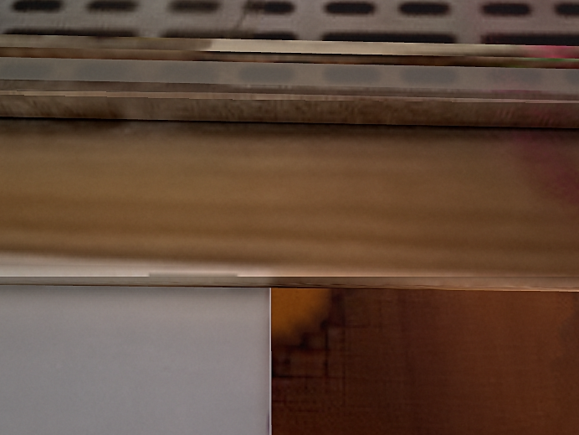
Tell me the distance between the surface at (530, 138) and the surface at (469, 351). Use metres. ~0.324m
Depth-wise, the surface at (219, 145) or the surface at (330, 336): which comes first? the surface at (219, 145)
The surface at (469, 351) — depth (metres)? ~0.558m
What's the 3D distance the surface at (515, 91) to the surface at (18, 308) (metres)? ~0.148m
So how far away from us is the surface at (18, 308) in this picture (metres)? ~0.239m
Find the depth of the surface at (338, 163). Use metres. ~0.252m
